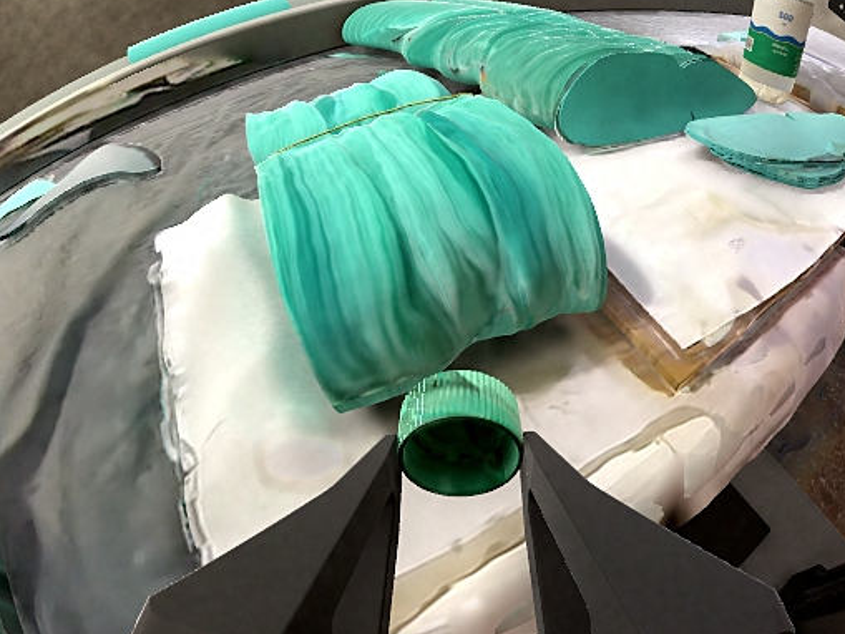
The actual distance between the green bottle cap at (449, 409) and the brown cardboard sheet at (658, 356) is close to 12 centimetres.
The estimated width of the green bottle cap at (449, 409) is 3 centimetres.
Ranking the brown cardboard sheet at (658, 356) and the green bottle cap at (449, 409) by depth, the farther comes out as the brown cardboard sheet.
